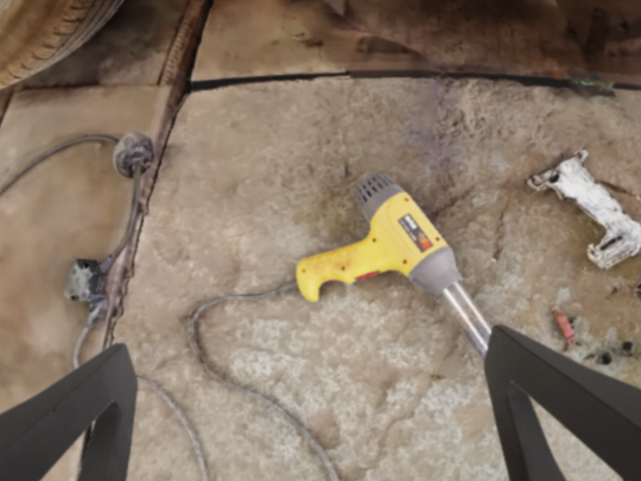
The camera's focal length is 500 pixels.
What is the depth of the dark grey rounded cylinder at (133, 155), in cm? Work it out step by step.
Real span ≈ 6.5 cm
Endpoints: (117, 172), (150, 139)
Span in pixels = √((150 - 117)² + (172 - 139)²) = 47 px
Depth = focal length · real span / span in pixels = 500 · 6.5 / 47 = 69.1 cm
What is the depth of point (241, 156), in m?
0.690
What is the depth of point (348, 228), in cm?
62.2
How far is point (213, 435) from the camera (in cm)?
59.7
